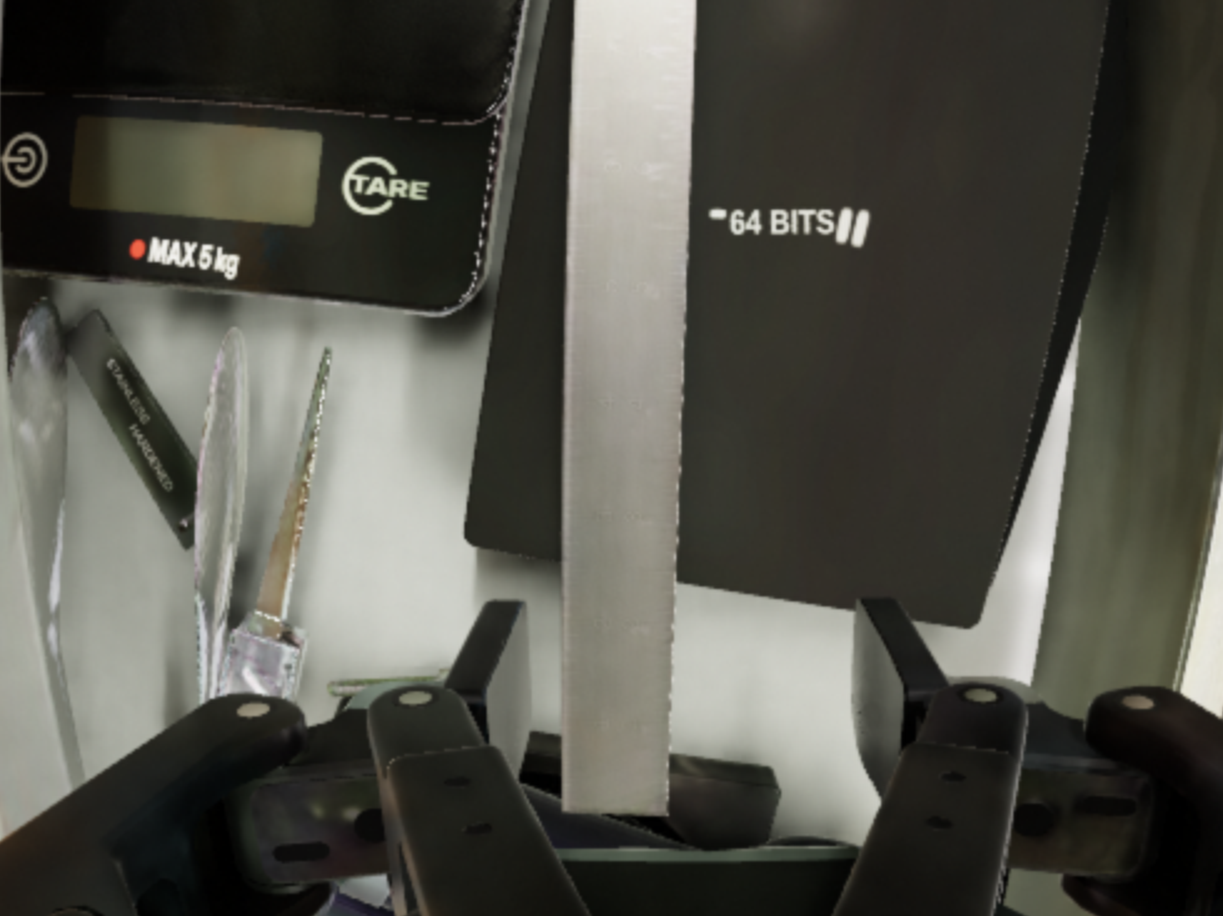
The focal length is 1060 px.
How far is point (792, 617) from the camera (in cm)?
28.6
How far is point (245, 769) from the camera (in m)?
0.105
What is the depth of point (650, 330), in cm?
22.7
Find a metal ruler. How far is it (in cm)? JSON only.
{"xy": [635, 520], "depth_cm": 23.5}
